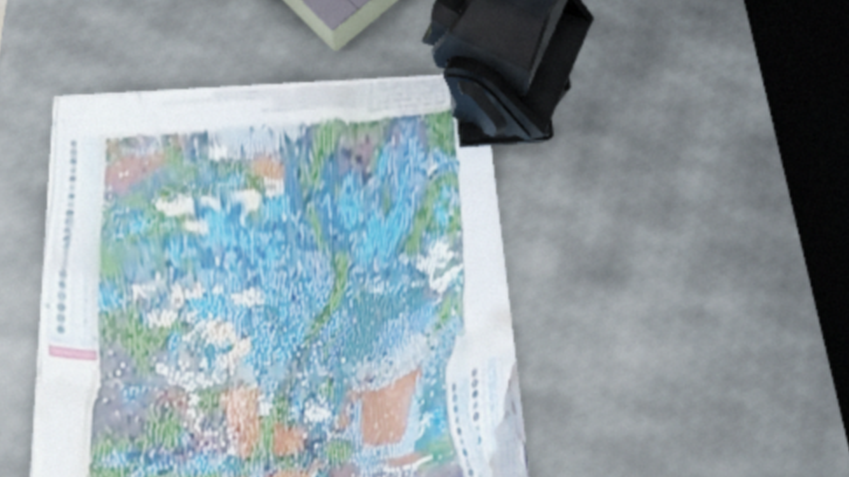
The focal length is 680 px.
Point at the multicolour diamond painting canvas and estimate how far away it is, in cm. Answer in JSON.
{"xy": [236, 460], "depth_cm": 41.8}
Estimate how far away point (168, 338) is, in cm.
43.4
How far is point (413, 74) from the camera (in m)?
0.50
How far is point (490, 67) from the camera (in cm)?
35.6
